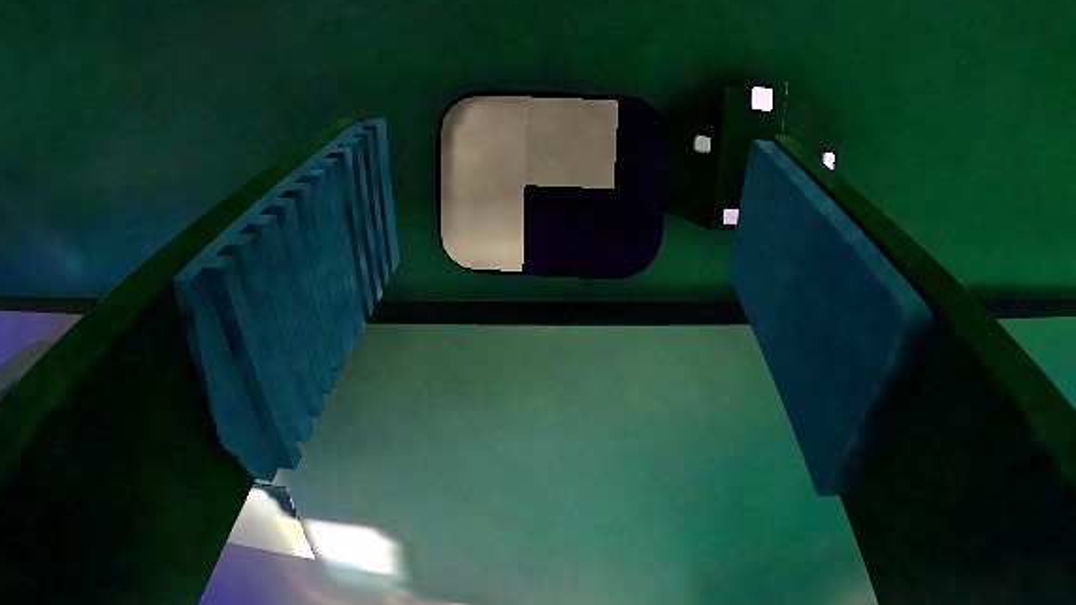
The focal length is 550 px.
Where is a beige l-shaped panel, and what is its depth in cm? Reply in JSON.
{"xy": [568, 149], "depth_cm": 10.1}
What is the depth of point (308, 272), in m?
0.054
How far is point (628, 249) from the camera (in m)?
0.107
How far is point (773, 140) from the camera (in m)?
0.074
